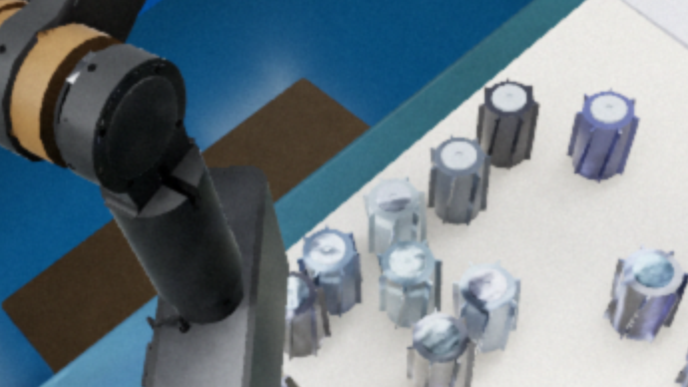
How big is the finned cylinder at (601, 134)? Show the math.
Physical span ≈ 7.8 cm
Edges: (587, 179), (616, 92)
Apparent span = √((616 - 587)² + (179 - 92)²) = 92 px
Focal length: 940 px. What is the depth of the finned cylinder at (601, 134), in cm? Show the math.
Depth = focal length × physical span / apparent span = 940 × 7.8 / 92 = 79.7 cm
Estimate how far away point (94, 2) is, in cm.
34.4
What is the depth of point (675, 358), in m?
0.701
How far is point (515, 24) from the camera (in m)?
0.924
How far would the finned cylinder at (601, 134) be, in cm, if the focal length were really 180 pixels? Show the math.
Depth = focal length × physical span / apparent span = 180 × 7.8 / 92 = 15.3 cm
